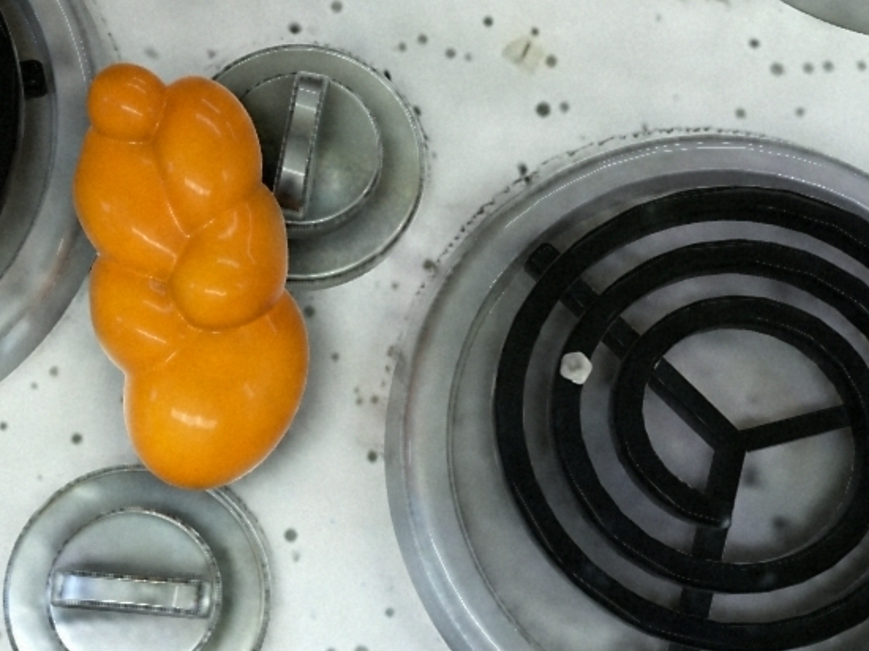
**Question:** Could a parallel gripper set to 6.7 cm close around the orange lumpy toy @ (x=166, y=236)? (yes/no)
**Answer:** Yes

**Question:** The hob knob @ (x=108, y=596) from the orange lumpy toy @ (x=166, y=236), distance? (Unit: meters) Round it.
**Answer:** Best guess: 0.07 m.

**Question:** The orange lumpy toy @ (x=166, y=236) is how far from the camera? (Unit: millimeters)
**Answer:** Maybe 238 mm.

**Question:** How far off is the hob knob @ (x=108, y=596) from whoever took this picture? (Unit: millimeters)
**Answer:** I'd estimate 234 mm.

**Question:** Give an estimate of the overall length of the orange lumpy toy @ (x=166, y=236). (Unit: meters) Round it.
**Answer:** Estimated 0.08 m.

